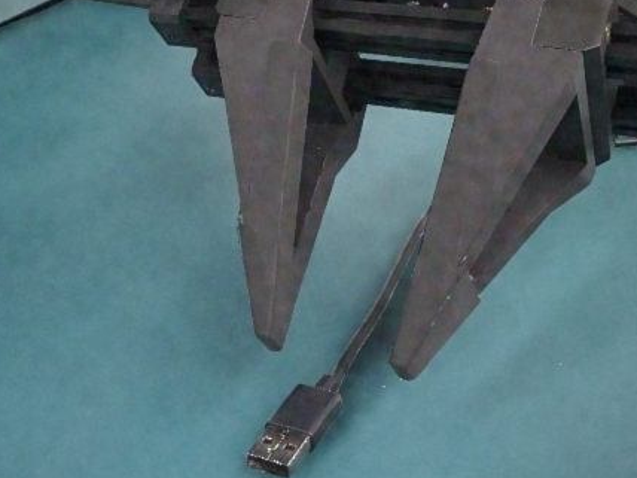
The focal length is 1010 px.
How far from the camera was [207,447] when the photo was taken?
0.867ft

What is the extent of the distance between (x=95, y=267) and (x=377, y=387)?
119 millimetres

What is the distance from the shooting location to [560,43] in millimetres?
231

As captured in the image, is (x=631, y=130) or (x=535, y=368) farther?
(x=535, y=368)

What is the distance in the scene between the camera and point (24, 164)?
1.416 ft

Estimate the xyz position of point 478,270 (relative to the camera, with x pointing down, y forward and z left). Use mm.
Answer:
(8, 253, -40)

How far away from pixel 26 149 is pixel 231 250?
14.0 cm

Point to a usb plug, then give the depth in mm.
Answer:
[277, 447], 254 mm

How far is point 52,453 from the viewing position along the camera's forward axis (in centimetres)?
26.4

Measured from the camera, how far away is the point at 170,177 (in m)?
0.413

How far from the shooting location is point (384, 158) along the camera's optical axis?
0.421 metres

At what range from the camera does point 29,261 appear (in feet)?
1.168

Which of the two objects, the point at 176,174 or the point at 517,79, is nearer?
the point at 517,79

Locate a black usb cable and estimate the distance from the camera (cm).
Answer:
[344, 364], 28.8 cm

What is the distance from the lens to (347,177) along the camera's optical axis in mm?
406

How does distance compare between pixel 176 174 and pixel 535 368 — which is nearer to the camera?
pixel 535 368

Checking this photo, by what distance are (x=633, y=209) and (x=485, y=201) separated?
0.517 feet

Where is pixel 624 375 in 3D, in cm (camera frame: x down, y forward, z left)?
(3.8, 28.4, -8.6)

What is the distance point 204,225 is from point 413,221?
7.7 cm
